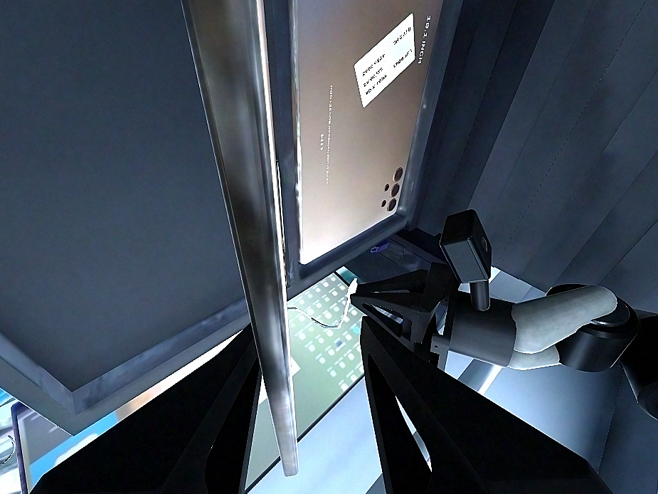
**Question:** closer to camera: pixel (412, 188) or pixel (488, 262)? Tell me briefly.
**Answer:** Pixel (488, 262) is closest.

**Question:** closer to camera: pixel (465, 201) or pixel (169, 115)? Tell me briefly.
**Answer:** Pixel (169, 115) is closest.

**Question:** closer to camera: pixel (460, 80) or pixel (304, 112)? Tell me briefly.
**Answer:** Pixel (304, 112) is closest.

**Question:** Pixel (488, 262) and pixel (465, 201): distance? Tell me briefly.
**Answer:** Somewhere around 19.0 cm.

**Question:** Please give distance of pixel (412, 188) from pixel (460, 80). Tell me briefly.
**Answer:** ~13.0 cm

